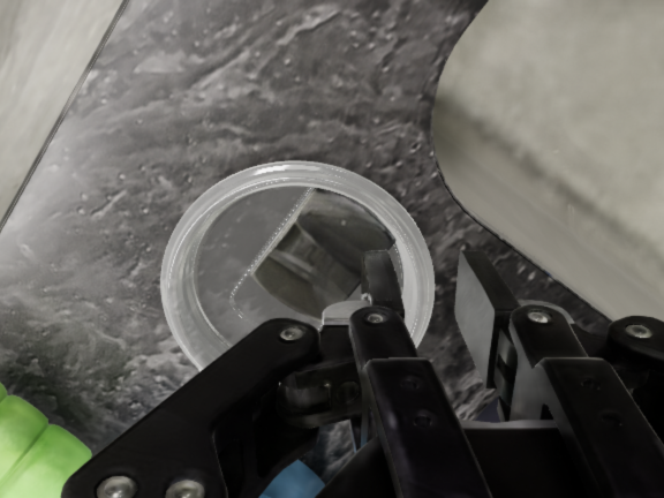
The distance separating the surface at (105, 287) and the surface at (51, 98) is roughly 96.1 cm.
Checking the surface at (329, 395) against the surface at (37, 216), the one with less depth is the surface at (329, 395).
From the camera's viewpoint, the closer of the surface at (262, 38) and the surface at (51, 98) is the surface at (262, 38).
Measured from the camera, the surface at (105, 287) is 20.5 cm away.
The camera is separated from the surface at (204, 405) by 9.9 cm.
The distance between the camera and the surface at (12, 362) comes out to 21.6 cm.
